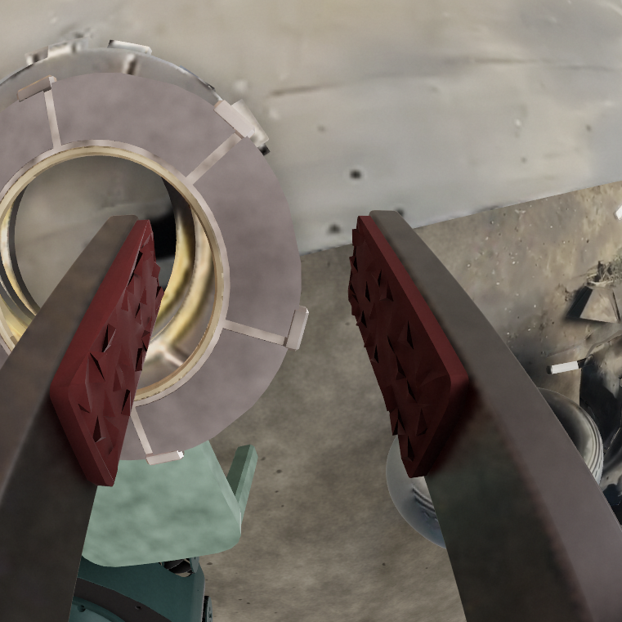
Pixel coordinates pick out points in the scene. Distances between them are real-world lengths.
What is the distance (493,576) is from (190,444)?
84 millimetres

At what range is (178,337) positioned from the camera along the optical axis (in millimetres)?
95

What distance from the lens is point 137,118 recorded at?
77 millimetres

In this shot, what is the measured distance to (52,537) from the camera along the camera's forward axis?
29 mm

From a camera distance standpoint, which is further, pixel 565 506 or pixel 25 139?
pixel 25 139

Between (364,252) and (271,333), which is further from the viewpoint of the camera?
(271,333)

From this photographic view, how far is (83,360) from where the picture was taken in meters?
0.036

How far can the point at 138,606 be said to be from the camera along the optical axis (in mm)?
552

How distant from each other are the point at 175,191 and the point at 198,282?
0.072 feet

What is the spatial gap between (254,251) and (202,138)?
2.7cm

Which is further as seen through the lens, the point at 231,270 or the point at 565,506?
the point at 231,270

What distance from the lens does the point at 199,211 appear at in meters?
0.085

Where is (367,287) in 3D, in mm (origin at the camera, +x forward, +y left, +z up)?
(64, -9, 4)

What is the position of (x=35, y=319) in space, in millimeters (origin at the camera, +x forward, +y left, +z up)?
(39, 30, -1)

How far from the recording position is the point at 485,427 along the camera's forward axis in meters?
0.034

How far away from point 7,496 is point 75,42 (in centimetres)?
9.7

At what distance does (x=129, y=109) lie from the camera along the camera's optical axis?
0.249 ft

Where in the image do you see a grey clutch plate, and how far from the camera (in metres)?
(112, 104), 0.075 metres
